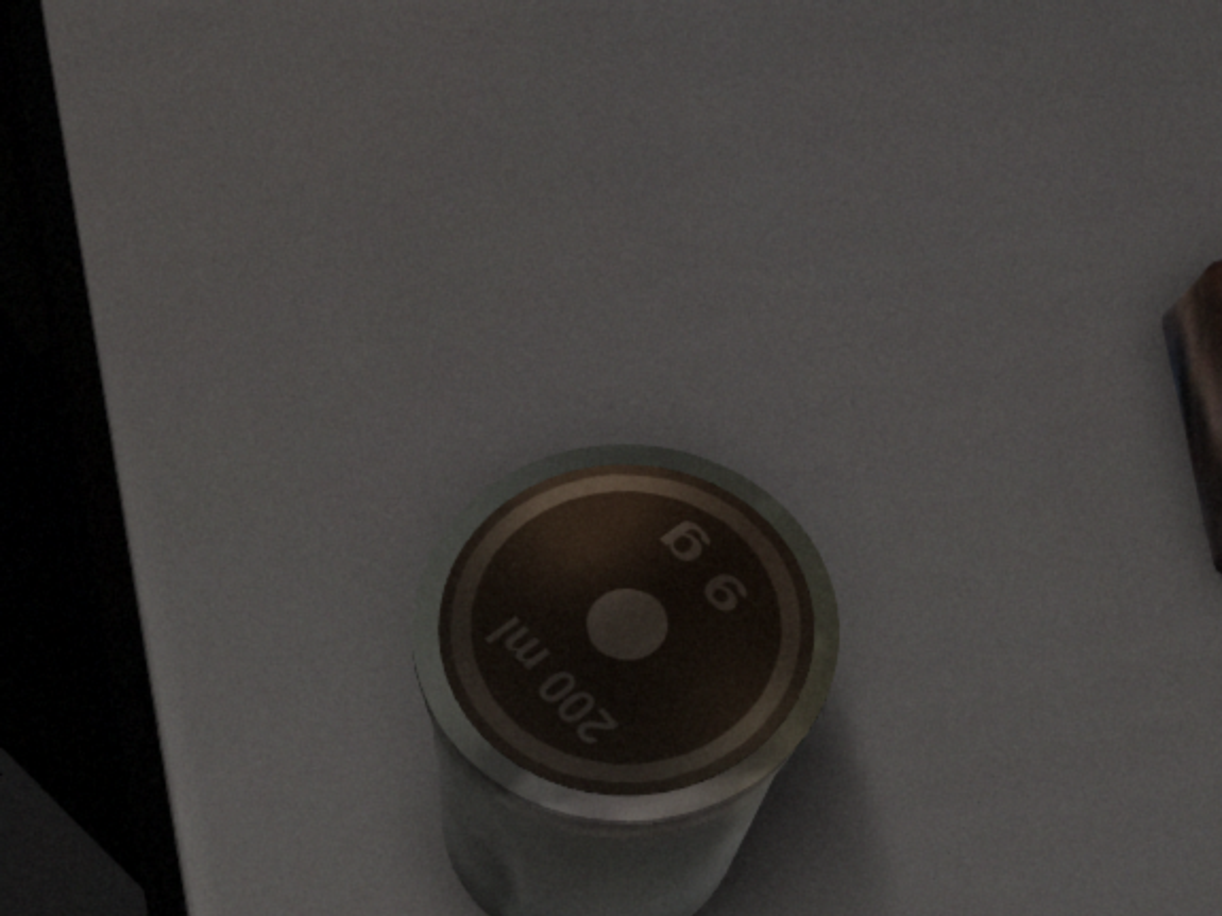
**Question:** 0.8in wide hole, the coffee pod at <593, 670> pass or not
**Answer:** No.

